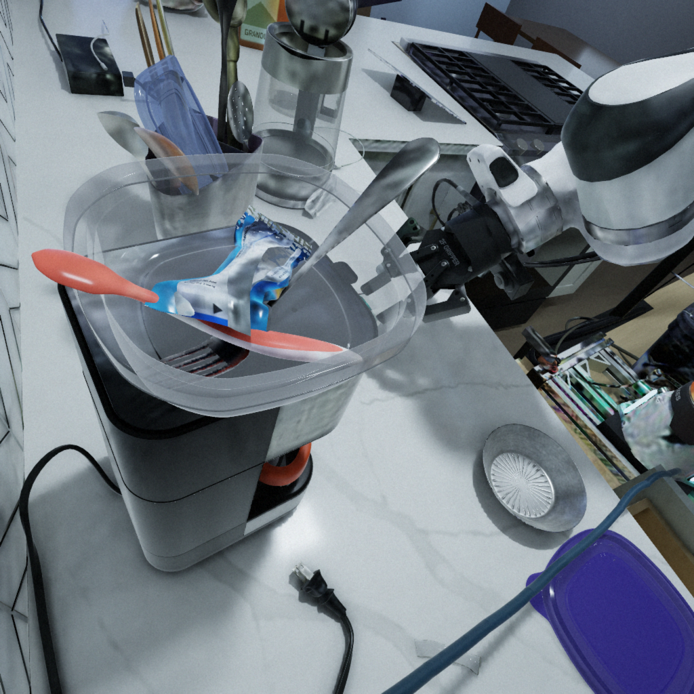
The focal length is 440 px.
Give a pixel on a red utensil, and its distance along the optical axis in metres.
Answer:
[107, 282], 0.189 metres

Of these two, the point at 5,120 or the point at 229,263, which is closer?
the point at 229,263

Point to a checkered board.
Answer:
(403,95)

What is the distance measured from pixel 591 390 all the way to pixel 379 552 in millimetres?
683

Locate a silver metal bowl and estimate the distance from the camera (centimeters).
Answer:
(526, 483), 54.6 centimeters

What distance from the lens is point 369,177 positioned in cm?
93.1

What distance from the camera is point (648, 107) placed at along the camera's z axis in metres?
0.324

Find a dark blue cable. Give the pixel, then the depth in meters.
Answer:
(448,655), 0.269 meters

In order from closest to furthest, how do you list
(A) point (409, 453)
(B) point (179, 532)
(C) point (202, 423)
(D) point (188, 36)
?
(C) point (202, 423), (B) point (179, 532), (A) point (409, 453), (D) point (188, 36)

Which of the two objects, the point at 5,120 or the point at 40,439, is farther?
the point at 5,120

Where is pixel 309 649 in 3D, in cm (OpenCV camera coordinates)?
(-3.3, 26.2, 38.1)

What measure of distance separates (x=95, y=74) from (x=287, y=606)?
95.4 centimetres

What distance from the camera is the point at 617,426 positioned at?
0.845 metres

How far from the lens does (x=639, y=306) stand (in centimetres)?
120.8

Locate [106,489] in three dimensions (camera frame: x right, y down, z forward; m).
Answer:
(-0.229, 0.136, 0.418)

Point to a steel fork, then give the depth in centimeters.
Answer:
[415, 156], 28.1 centimeters

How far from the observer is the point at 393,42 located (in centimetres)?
161.5

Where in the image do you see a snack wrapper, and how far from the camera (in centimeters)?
(209, 301), 20.7 centimeters

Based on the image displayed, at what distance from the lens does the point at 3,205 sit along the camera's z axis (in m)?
0.527

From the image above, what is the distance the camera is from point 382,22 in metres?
1.743

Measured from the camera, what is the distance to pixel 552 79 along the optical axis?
176.0cm

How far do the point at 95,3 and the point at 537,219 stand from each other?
1305mm

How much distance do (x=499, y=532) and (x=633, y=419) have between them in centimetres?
50.3
